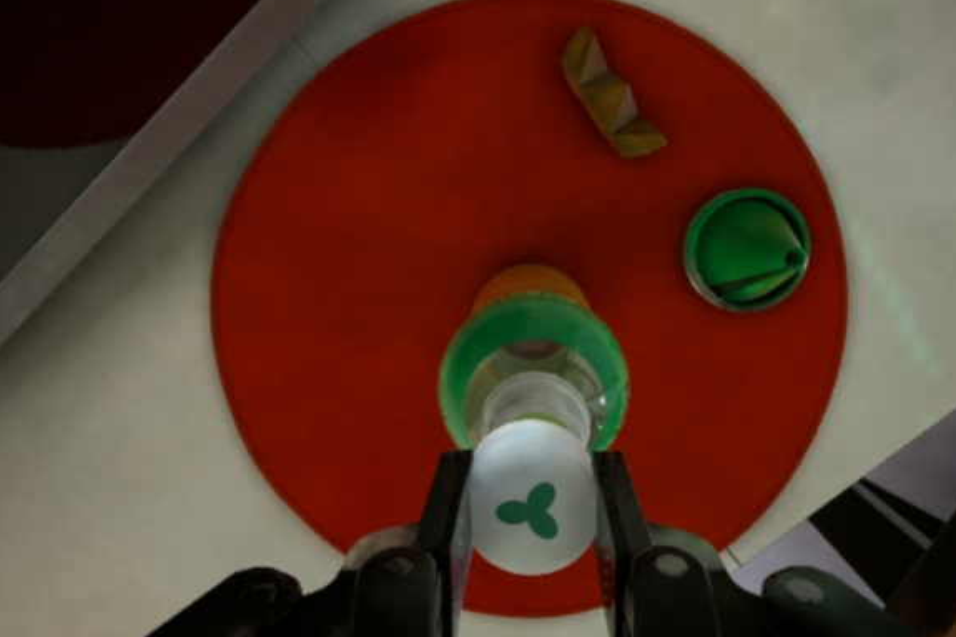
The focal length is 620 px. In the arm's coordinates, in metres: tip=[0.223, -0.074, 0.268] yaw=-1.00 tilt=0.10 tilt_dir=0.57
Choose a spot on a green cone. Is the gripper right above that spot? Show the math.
Green cone: at (735, 258)
Going straight down, the gripper lands at: (528, 322)
Error right in the picture: about 0.109 m
Error up in the picture: about 0.040 m
Picture right, in the arm's axes = (cos(yaw), sin(yaw)) = (cos(-1.00), sin(-1.00)) = (0.540, -0.841)
Picture up, in the arm's axes = (-sin(yaw), cos(yaw)) = (0.841, 0.540)
Move = error right * picture right + error up * picture up = 0.109 * (0.540, -0.841) + 0.040 * (0.841, 0.540) = (0.092, -0.070) m
New position = tip + move = (0.223, -0.074) + (0.092, -0.070) = (0.315, -0.144) m
Distance to move = sqrt(0.092^2 + (-0.070)^2) = 0.116 m
Lined up (within 0.02 m)? 0.116 >= 0.02, so no
